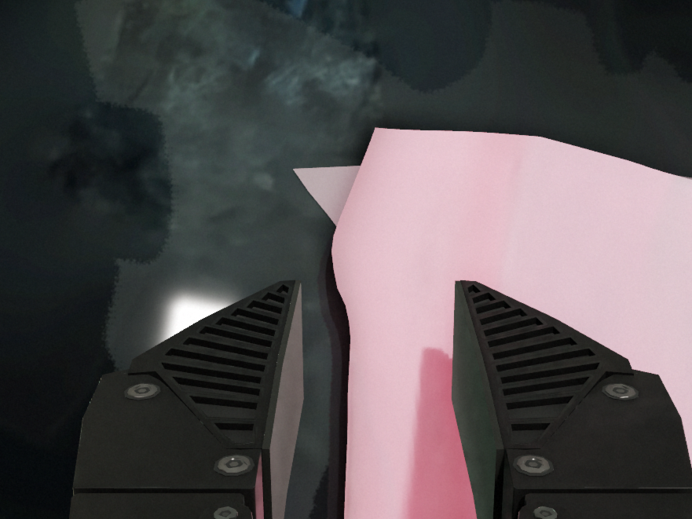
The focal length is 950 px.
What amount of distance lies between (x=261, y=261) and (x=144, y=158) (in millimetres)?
41

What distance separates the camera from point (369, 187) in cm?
24.5

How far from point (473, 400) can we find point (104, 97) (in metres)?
0.138

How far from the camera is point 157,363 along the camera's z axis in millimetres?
161

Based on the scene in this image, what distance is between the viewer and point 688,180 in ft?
0.886

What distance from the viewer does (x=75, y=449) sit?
226 mm

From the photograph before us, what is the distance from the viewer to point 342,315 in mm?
245

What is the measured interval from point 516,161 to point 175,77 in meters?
0.094

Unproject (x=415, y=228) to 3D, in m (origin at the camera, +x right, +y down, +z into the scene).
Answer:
(0.018, -0.008, 0.240)

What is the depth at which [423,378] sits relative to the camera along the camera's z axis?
22.3cm

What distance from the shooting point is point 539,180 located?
0.253 metres

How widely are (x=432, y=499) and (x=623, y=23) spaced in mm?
157

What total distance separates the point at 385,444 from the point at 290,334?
58mm

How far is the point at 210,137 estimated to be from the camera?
25.3 cm

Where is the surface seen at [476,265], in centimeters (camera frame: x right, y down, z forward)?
(3.2, 0.2, 23.6)

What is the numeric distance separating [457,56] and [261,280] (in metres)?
0.087

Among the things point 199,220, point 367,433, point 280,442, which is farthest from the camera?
point 199,220

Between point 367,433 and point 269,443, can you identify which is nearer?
point 269,443

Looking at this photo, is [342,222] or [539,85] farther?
[539,85]

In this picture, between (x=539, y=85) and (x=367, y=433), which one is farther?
(x=539, y=85)

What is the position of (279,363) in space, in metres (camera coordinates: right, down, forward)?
(-0.011, 0.017, 0.160)

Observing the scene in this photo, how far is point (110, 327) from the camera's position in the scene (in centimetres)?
23.5

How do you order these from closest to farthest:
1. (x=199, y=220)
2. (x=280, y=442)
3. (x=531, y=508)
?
(x=531, y=508) < (x=280, y=442) < (x=199, y=220)
